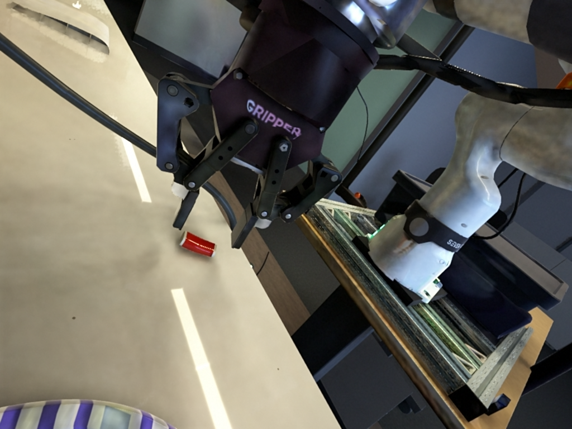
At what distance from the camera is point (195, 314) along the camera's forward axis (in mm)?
195

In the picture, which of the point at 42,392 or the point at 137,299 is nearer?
the point at 42,392

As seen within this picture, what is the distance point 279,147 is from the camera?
18.8 centimetres

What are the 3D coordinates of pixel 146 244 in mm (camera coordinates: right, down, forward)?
(-110, 23, 220)

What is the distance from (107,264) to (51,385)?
77 millimetres

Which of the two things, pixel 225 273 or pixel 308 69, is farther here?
pixel 225 273

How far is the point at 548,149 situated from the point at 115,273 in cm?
55.1

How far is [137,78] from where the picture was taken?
0.507 meters

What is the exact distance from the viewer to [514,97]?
7.06 inches

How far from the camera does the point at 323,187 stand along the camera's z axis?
0.216 metres

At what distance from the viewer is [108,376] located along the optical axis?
140 mm

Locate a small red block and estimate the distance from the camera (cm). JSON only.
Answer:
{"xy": [187, 242], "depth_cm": 23.4}

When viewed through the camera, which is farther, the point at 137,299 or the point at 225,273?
the point at 225,273

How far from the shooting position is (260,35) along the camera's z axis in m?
0.149

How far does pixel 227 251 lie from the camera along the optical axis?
0.269 metres

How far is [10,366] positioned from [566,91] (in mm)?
319

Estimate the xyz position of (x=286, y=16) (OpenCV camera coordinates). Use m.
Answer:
(0.000, -0.099, 0.140)

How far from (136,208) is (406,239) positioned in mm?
465

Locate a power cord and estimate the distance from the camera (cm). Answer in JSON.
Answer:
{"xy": [102, 119], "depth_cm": 21.0}
